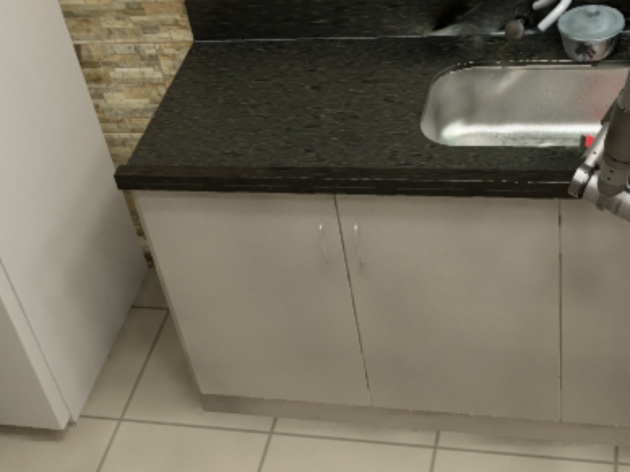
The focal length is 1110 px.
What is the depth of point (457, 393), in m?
2.791
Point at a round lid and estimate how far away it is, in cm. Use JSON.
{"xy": [595, 23], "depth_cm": 251.5}
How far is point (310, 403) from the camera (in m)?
2.993
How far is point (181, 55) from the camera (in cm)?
302.5
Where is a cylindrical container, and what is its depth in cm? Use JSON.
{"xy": [588, 51], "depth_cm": 253.5}
